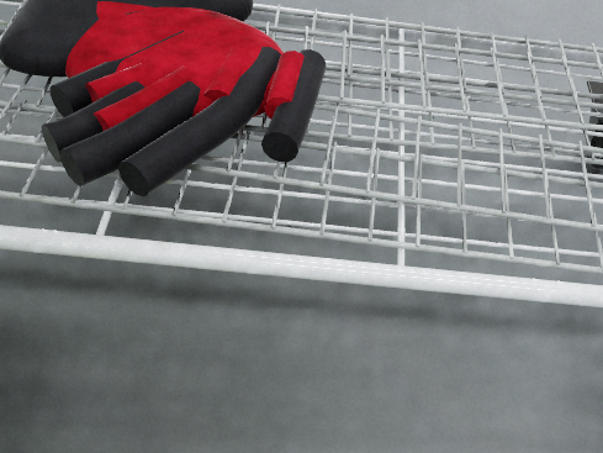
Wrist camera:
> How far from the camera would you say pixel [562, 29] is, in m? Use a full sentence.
Pixel [562, 29] is at a depth of 0.805 m.
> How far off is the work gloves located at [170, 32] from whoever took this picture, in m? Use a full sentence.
Relative to the camera, the work gloves located at [170, 32] sits at a depth of 0.488 m.
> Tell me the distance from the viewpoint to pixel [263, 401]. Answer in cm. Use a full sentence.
The range from the camera to pixel [263, 401] is 47.1 cm.
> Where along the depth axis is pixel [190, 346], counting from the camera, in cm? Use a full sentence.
Pixel [190, 346] has a depth from the camera of 49.8 cm.
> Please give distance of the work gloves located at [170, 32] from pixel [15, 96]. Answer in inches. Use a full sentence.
Between the work gloves located at [170, 32] and pixel [15, 96], the distance is 3.8 in.
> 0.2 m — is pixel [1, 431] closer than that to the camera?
no
